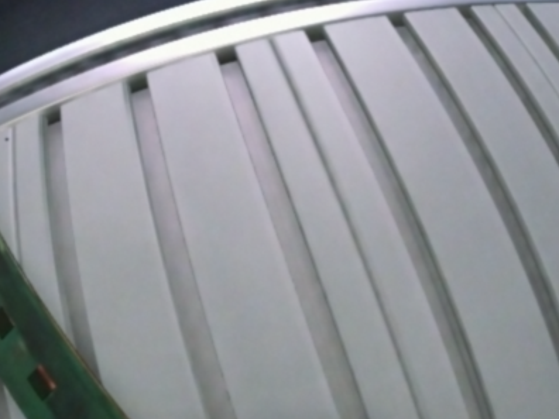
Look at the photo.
- If I'm looking through this camera, how far away is the memory module at (4, 333)? (Unit: cm) Answer in JSON.
- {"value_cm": 12.9}
- what is distance of the spot at pixel (491, 271) to the camera
(Unit: cm) Answer in JSON.
- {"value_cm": 13.8}
- Guess how far the spot at pixel (397, 258) is from the lens. (Unit: cm) Answer in JSON.
- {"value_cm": 14.0}
- Depth of the spot at pixel (480, 377) from the viewer? (Unit: cm) Answer in JSON.
- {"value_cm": 12.5}
